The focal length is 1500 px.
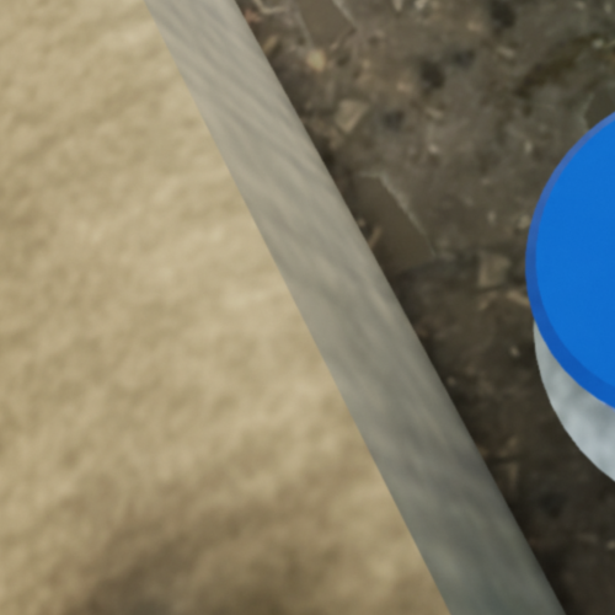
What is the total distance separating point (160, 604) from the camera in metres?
0.334

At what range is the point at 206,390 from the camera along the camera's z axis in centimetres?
34.6

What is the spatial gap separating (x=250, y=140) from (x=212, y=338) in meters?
0.075

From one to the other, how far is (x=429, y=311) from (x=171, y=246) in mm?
104

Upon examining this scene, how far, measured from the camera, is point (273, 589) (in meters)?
0.325

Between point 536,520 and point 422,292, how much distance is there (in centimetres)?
7.7

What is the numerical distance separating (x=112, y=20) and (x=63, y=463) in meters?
0.116

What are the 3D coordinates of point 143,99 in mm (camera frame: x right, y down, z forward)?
(-41, -53, 380)

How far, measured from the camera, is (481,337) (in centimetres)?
42.9

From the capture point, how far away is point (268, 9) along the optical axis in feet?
1.631

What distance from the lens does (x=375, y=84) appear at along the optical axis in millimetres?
471

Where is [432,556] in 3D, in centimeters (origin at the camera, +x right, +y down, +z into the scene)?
(2.7, 5.3, 32.3)

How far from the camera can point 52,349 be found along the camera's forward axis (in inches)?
14.44

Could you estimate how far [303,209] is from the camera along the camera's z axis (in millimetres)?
409

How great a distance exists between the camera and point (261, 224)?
363 mm

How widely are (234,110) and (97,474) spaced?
0.112 meters

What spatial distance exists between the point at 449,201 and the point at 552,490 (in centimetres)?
9.4

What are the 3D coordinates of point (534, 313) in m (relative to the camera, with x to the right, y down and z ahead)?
(0.040, 0.001, 0.264)
